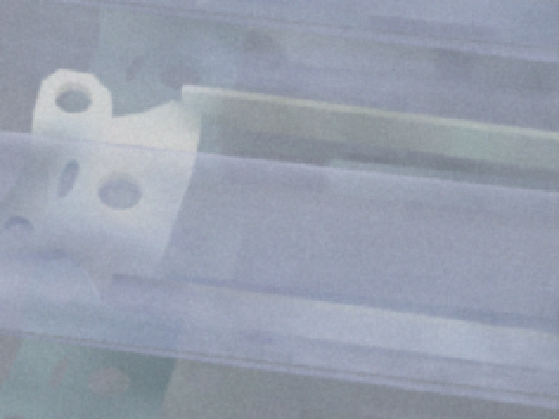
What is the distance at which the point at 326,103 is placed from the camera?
1.488 ft

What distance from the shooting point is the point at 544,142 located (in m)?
0.45

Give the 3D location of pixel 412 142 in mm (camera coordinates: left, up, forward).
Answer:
(-15, 7, 453)

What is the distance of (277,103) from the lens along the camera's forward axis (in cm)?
45.4

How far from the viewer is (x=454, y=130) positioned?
0.45 meters

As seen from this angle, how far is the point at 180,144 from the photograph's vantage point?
45.4 cm

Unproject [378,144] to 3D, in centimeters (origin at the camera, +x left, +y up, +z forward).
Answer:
(-1.1, 0.7, 45.5)

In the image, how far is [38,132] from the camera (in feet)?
1.49

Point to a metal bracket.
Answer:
(315,120)

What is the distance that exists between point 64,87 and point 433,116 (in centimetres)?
4.1

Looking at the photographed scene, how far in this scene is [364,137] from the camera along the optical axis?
0.45 m

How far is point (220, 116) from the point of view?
1.501ft
